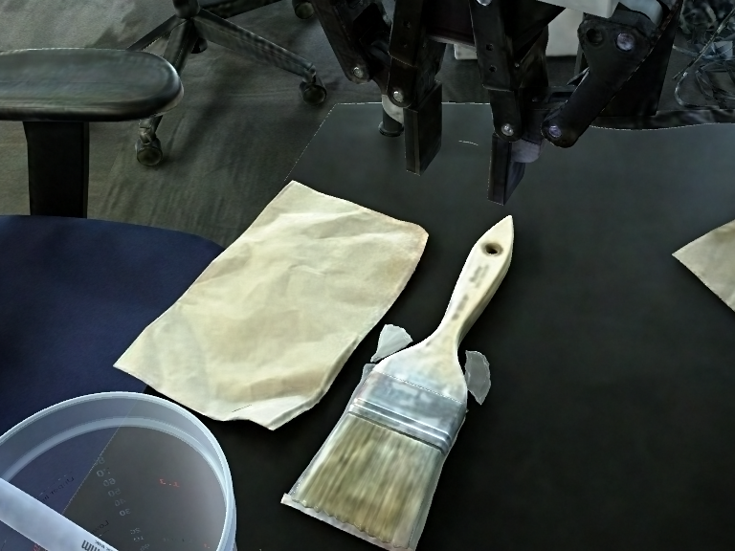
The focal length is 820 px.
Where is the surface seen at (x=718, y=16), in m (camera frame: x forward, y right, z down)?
(1.822, 0.774, -0.571)

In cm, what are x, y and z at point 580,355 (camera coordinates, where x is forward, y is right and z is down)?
(41.5, 10.7, 4.0)

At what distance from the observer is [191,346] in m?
0.427

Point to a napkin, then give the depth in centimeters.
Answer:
[270, 320], 43.8 centimeters

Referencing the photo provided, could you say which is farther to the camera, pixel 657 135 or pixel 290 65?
pixel 290 65

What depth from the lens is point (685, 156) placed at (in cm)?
51.2

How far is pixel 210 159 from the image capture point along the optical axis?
1676mm

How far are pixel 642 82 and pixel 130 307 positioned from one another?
45.81 inches

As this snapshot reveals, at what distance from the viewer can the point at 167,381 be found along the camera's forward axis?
412 millimetres

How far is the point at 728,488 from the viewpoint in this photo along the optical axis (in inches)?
14.28

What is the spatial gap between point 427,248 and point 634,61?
22.3cm

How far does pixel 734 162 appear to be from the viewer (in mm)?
506

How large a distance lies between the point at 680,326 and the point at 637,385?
4.6 centimetres

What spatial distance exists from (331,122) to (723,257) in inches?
10.29

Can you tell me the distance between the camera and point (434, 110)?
347 millimetres

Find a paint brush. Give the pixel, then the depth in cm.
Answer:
(372,491), 35.8 cm

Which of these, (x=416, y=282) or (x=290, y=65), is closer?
(x=416, y=282)

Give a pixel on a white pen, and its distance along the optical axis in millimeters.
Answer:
(42, 527), 265 millimeters

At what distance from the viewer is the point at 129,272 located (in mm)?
814

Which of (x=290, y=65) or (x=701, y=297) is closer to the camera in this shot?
(x=701, y=297)
